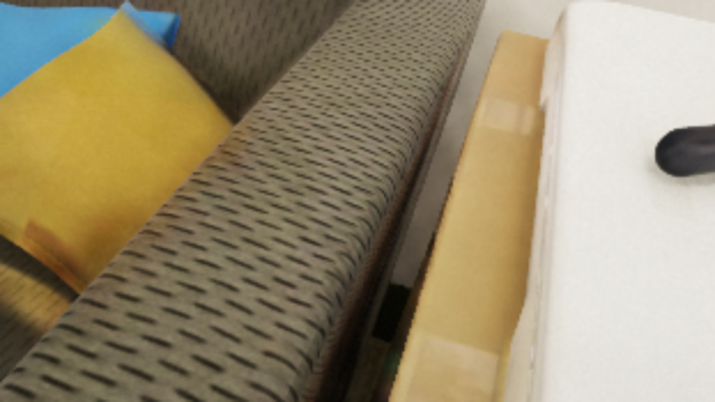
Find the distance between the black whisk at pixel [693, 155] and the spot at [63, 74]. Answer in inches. 17.0 inches
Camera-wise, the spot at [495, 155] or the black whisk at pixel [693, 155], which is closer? the black whisk at pixel [693, 155]
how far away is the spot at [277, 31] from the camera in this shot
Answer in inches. 26.0 inches
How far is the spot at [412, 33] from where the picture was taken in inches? 23.5 inches
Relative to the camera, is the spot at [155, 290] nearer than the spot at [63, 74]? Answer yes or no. yes
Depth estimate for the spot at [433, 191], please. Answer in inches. 38.4 inches
